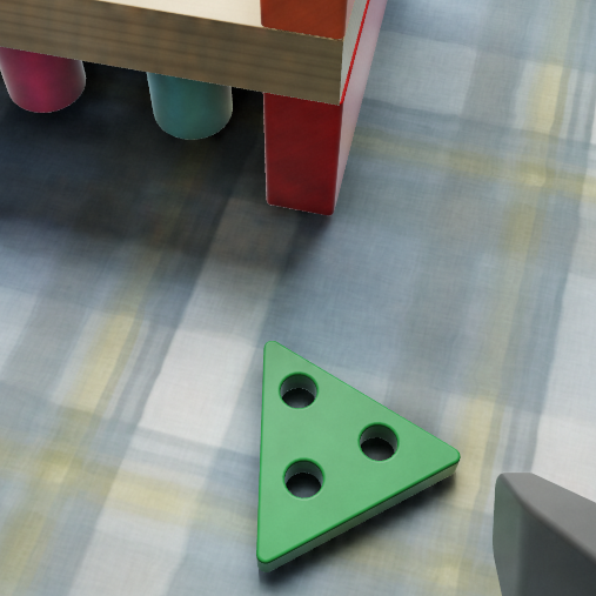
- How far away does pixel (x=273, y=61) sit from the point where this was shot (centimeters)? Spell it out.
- Twenty-two centimetres
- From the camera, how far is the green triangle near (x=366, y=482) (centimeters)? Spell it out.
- Twenty-two centimetres
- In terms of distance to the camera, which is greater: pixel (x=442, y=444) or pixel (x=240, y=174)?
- Pixel (x=240, y=174)
